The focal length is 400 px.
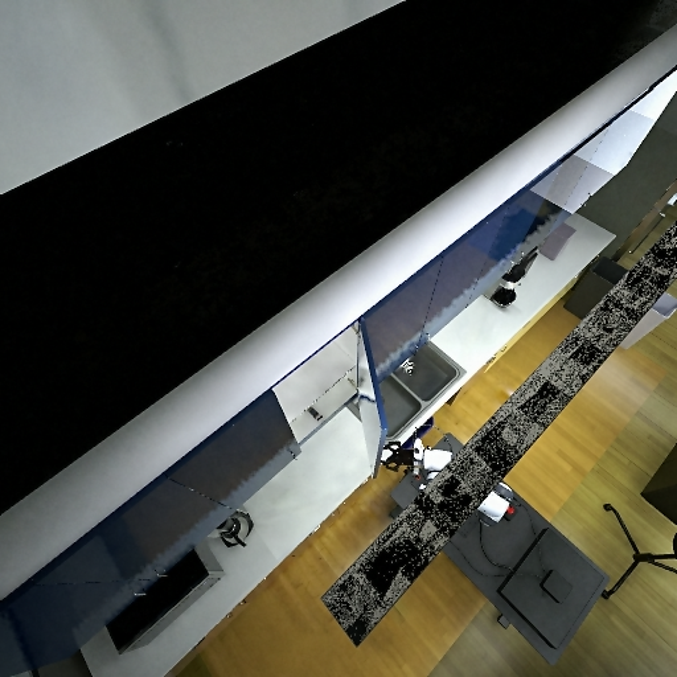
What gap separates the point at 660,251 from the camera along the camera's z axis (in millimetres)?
1211

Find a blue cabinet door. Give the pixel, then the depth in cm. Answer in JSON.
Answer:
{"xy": [410, 300], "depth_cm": 176.1}

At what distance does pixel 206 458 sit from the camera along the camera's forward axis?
1383 mm

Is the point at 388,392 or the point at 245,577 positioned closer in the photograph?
the point at 245,577

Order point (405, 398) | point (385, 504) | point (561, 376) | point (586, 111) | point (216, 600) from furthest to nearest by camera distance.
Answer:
point (385, 504) → point (405, 398) → point (216, 600) → point (586, 111) → point (561, 376)

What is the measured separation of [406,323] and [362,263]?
69.3cm

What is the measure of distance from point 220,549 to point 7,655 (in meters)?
1.200

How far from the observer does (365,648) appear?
2854mm

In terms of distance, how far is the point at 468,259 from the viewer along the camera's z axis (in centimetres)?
195.0

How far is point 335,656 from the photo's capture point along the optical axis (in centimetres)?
283.8

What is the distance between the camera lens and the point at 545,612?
2.195 metres

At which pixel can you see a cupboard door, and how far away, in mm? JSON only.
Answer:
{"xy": [181, 517], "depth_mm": 1575}

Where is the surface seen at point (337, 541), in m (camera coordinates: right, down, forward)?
(-0.005, 1.612, 3.198)

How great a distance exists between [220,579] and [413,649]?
1.530 metres

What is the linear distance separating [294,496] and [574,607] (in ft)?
5.510

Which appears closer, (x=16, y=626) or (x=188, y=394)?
(x=188, y=394)

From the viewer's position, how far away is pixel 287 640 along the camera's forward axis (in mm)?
2892

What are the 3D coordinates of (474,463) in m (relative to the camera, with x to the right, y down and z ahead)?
(0.311, 0.287, 0.924)

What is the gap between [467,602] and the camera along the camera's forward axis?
9.738 feet
